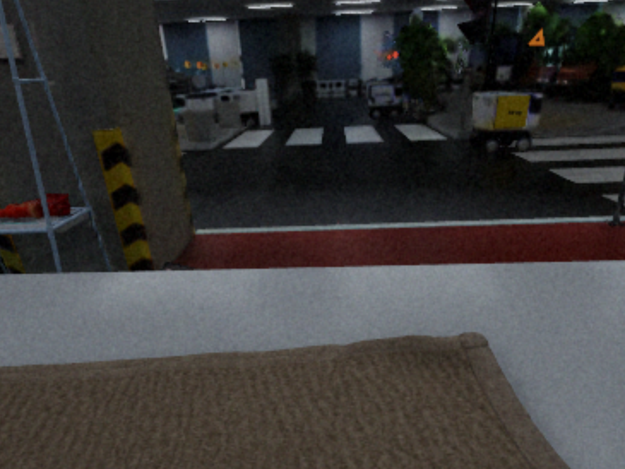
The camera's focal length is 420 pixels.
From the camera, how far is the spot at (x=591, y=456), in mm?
224 millimeters.
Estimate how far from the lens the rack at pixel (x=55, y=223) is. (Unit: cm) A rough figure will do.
176 centimeters.
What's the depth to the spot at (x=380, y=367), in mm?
286 millimeters.
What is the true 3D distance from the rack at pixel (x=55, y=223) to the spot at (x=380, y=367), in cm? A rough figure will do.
184 centimeters.
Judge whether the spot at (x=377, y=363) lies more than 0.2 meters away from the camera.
Yep.
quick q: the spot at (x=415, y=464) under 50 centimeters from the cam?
Yep.
